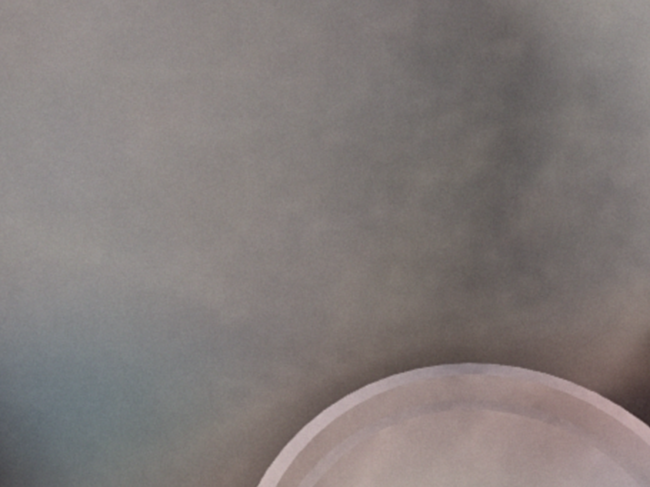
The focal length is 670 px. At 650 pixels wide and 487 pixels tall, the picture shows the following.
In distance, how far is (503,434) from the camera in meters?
0.085

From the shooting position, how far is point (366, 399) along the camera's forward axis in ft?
0.265

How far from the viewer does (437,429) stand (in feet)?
0.281

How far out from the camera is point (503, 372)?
0.082 meters

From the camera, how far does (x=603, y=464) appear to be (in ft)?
0.251

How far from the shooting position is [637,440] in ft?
0.236

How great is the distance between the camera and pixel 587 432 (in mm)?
78
